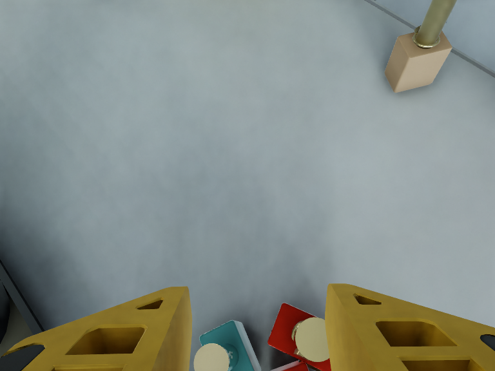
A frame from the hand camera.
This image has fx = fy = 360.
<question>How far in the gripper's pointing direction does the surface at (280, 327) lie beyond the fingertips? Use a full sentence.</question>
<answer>In the gripper's forward direction, the gap from the tips to the surface at (280, 327) measures 6.1 cm.</answer>
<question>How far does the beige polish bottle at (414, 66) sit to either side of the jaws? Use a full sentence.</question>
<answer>The left-right offset of the beige polish bottle at (414, 66) with respect to the end effector is 11.5 cm to the right.</answer>
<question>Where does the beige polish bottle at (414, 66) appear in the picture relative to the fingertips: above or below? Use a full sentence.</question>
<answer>In the picture, the beige polish bottle at (414, 66) is above the fingertips.</answer>
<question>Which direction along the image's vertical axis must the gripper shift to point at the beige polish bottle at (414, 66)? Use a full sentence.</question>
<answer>In the wrist camera image, pointing straight at the beige polish bottle at (414, 66) requires the gripper to move up.</answer>
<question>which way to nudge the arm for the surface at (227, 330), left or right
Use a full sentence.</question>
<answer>The side of the gripper that the surface at (227, 330) is on is the left.</answer>
